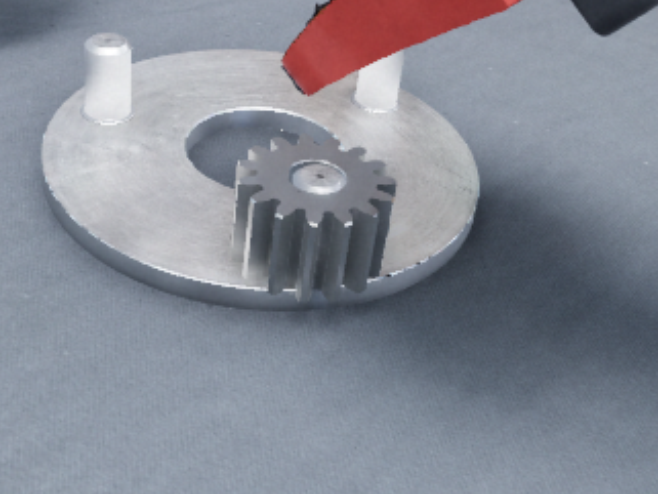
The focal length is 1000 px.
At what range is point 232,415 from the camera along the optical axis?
9.41 inches

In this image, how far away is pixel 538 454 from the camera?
24.1 centimetres

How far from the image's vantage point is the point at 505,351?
26.8 cm

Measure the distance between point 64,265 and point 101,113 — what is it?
0.06 metres

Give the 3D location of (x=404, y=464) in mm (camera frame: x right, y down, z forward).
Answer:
(17, 49, 234)

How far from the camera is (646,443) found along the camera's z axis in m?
0.25

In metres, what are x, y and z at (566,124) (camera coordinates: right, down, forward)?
(0.088, -0.046, 0.371)

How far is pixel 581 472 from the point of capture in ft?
0.78

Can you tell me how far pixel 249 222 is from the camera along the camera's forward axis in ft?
0.83

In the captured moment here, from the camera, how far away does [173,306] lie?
0.27 metres

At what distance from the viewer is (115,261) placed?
0.890 ft

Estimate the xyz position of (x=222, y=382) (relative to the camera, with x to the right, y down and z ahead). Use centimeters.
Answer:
(-2.6, 3.2, 24.7)

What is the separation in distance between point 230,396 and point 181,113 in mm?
118

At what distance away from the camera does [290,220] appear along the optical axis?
0.817ft

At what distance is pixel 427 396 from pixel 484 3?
10.3 centimetres
